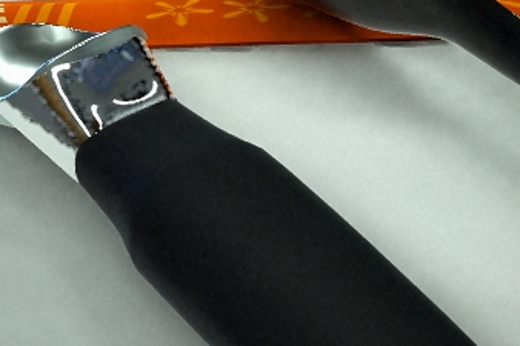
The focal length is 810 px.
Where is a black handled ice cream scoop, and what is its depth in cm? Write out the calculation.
Position in the image: (214, 205)
Edges: (196, 332), (321, 200)
Size in pixels = sqrt((321 - 196)**2 + (332 - 200)**2) = 182 px
Actual size ~ 3.3 cm
Distance = focal length * actual size / size in pixels = 810 * 3.3 / 182 = 14.7 cm
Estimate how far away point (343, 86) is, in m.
0.216
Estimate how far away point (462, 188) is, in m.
0.184
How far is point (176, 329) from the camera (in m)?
0.160
